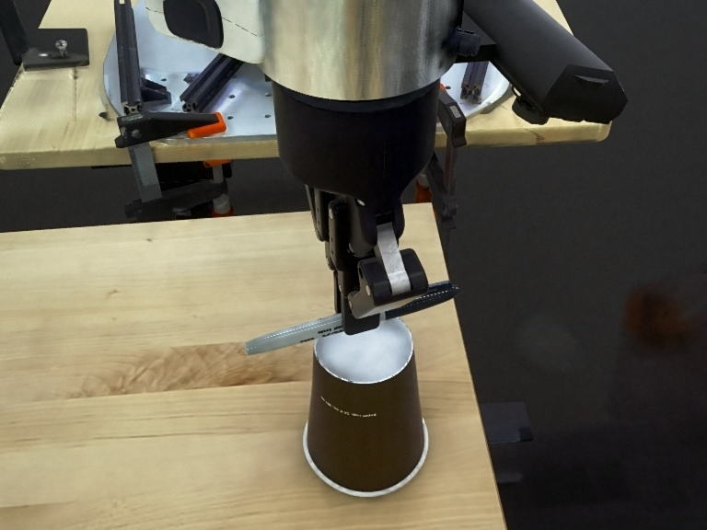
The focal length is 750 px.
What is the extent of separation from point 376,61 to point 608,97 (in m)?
0.103

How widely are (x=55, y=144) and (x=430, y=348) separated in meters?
0.465

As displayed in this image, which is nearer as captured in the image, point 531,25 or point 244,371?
point 531,25

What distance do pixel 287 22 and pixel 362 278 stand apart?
0.128 m

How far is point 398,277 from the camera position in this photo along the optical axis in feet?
1.144

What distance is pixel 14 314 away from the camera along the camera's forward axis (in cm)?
62.7

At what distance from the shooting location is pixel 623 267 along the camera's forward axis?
1857 mm

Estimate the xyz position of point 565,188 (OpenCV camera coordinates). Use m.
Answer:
(0.584, -0.212, 2.073)

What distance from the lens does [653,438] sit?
1520 millimetres

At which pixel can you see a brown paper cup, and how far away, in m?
(376, 424), 0.461 m

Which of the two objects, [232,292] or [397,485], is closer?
[397,485]

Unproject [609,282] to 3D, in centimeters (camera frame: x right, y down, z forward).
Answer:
(62.0, 4.3, 182.1)

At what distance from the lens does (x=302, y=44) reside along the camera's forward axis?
28.0cm

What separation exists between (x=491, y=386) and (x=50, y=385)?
1180mm

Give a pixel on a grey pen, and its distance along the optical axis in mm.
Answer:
(270,339), 438 mm

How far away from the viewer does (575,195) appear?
2051 millimetres

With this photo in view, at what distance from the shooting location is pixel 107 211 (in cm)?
205.2

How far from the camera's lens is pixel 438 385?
22.30 inches

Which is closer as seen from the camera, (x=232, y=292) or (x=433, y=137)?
(x=433, y=137)
